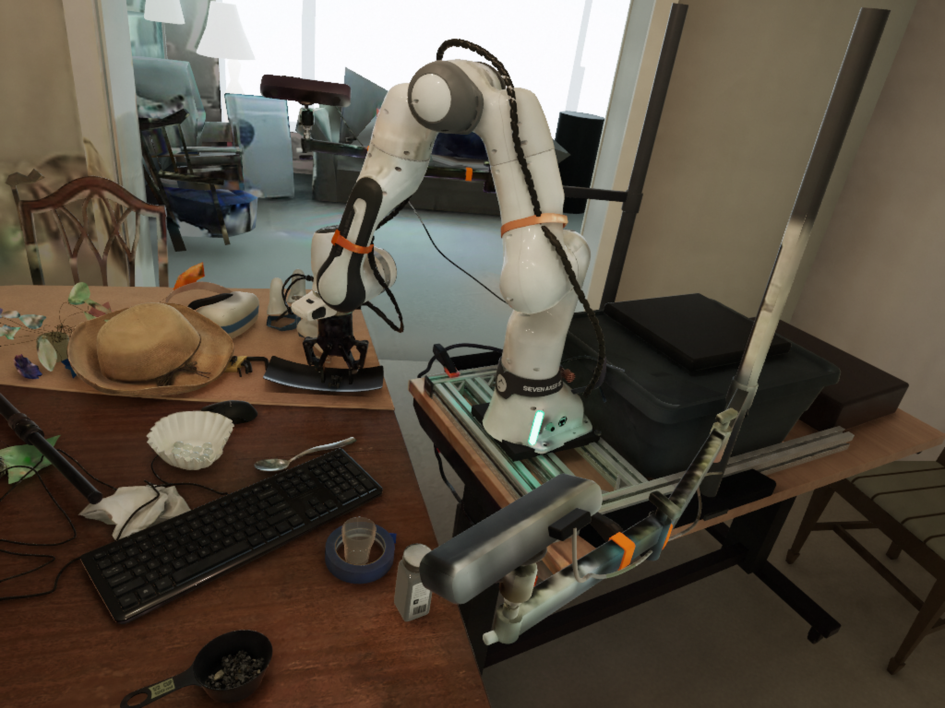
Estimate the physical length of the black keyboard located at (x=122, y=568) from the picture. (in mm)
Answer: About 444 mm.
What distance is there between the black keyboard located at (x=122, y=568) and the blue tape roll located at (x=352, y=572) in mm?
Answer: About 326 mm.
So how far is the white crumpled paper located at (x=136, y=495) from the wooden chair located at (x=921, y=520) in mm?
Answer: About 2015 mm.
